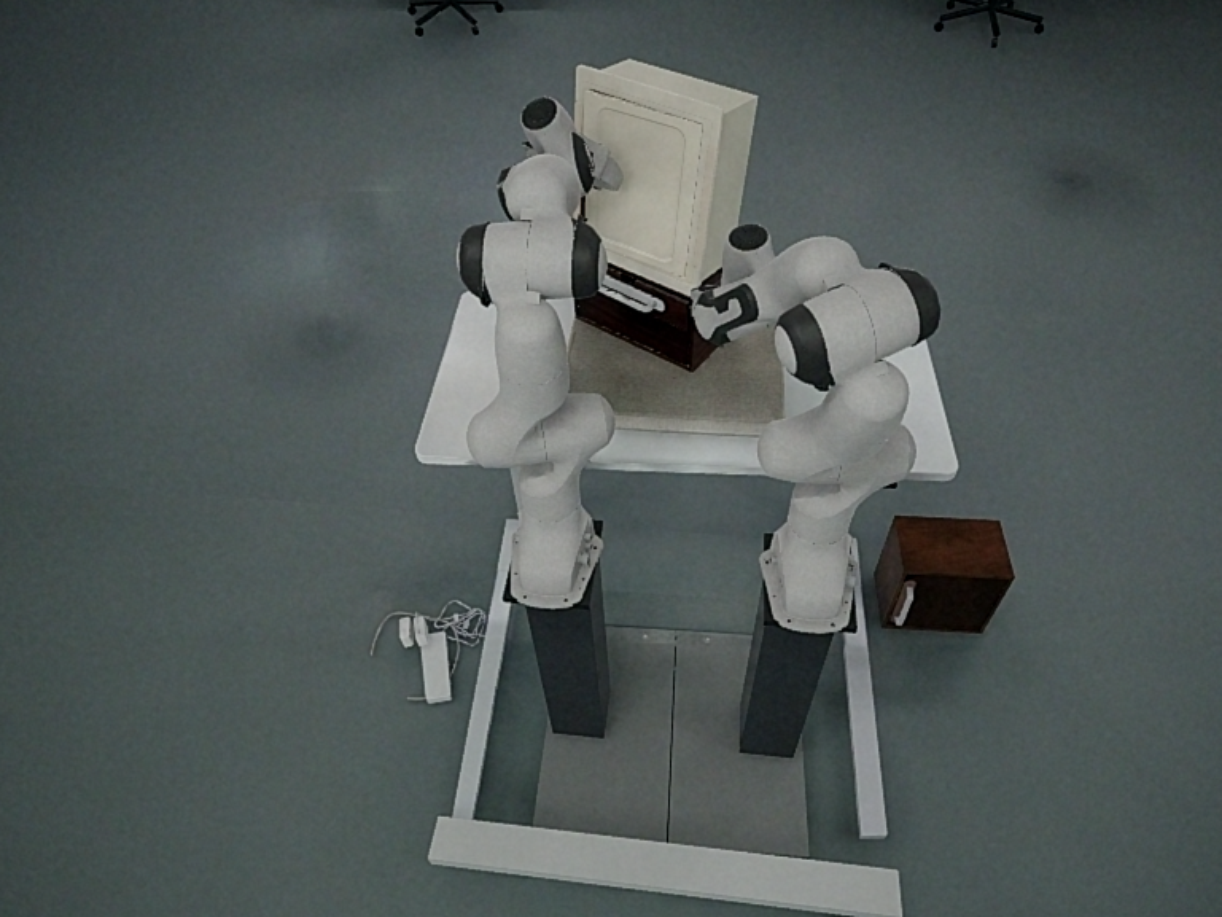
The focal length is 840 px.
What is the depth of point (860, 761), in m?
2.166
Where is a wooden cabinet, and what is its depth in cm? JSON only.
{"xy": [942, 569], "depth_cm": 227.6}
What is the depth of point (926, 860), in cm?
207.5
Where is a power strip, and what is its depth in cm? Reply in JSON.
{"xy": [433, 678], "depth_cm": 241.3}
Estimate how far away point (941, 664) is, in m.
2.417
